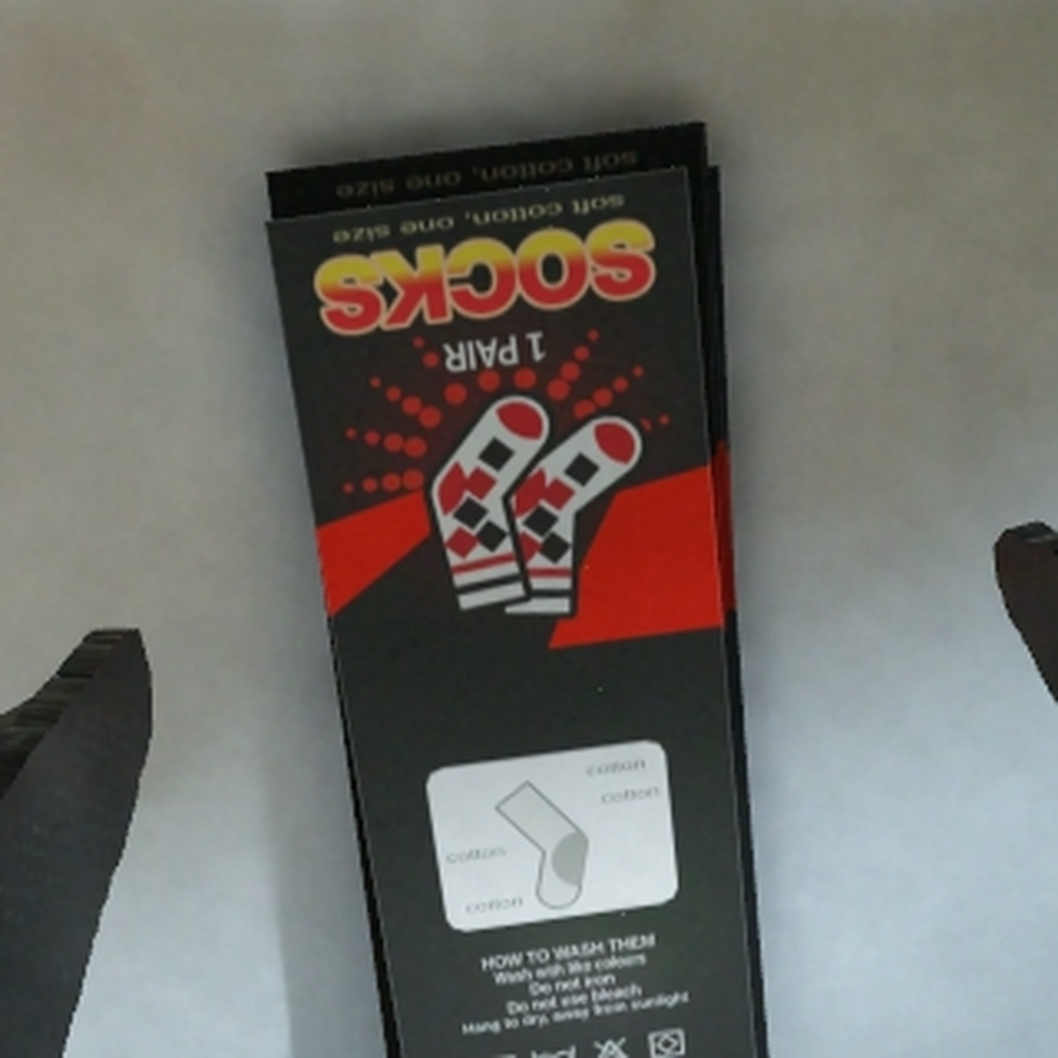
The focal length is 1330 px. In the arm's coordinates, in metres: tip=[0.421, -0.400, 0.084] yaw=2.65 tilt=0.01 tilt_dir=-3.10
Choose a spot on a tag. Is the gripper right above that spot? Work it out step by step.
Tag: at (524, 371)
Where the gripper would land: (512, 420)
Offset right in the image ≈ 0.003 m
Offset up in the image ≈ 0.007 m
Image right, in the arm's axes = (cos(yaw), sin(yaw)) = (cos(2.65), sin(2.65)) = (-0.882, 0.472)
Image up, in the arm's axes = (-sin(yaw), cos(yaw)) = (-0.472, -0.882)
Move = offset right · image right + offset up · image up = 0.003 · (-0.882, 0.472) + 0.007 · (-0.472, -0.882) = (-0.006, -0.005) m
Goal = tip + move = (0.421, -0.400) + (-0.006, -0.005) = (0.415, -0.405) m
Distance to move = √((-0.006)² + (-0.005)²) = 0.008 m
Lined up (within 0.02 m)? 0.008 < 0.02, so yes
